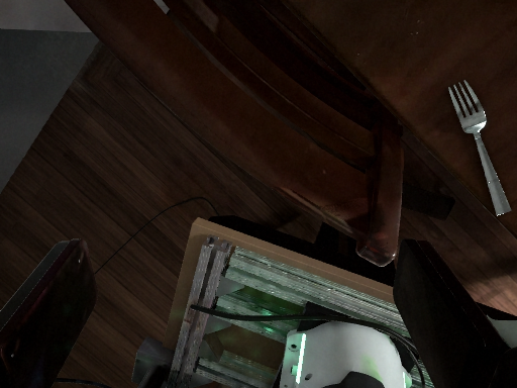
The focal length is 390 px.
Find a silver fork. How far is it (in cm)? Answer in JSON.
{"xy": [497, 197], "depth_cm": 50.3}
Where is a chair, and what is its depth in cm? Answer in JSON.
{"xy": [320, 174], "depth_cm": 39.6}
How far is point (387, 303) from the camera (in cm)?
57.2
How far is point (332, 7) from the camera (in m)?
0.463
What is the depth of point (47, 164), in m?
1.529
